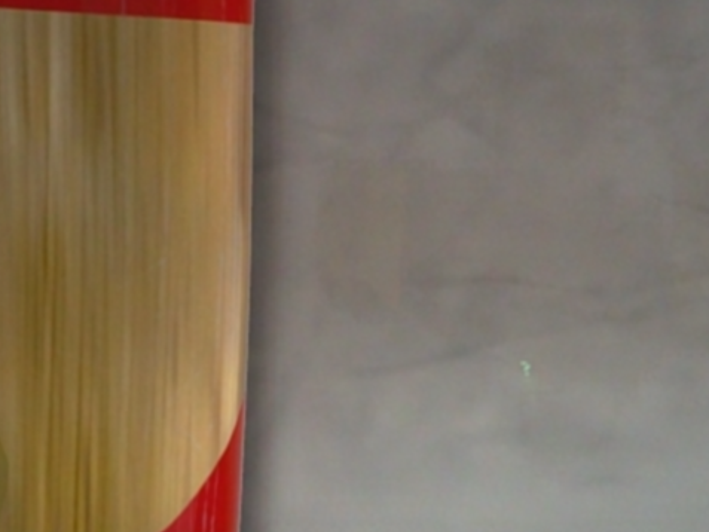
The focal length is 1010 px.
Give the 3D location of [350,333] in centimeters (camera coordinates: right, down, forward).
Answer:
(-0.1, 1.4, 21.3)

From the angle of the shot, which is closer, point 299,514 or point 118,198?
point 118,198

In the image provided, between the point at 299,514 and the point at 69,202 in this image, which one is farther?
the point at 299,514

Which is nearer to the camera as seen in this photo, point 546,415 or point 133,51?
point 133,51

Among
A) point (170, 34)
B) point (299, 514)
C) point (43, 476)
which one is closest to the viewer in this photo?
point (170, 34)

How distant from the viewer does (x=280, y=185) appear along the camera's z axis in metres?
0.21

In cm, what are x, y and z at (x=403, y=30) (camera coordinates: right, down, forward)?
(1.0, -4.7, 20.0)

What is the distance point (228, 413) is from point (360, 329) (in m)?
0.03

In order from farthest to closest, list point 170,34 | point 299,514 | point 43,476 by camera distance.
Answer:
point 299,514 > point 43,476 > point 170,34

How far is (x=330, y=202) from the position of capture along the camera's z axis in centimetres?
20.9

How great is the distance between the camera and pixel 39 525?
0.674ft

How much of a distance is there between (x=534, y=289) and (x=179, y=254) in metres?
0.07

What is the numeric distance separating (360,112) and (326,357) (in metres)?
0.05

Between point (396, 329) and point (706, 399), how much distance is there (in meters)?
0.07

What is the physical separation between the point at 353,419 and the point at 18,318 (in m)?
0.07

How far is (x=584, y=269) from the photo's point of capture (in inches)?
7.95

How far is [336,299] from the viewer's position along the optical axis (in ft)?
0.70

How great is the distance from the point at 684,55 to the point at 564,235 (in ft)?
0.14

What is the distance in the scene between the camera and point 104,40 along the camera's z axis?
0.18 metres

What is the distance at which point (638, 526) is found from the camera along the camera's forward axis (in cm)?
21.0

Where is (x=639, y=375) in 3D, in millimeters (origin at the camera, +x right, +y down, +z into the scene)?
(58, 22, 204)

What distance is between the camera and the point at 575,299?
203 millimetres

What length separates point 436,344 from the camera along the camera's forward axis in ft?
0.69
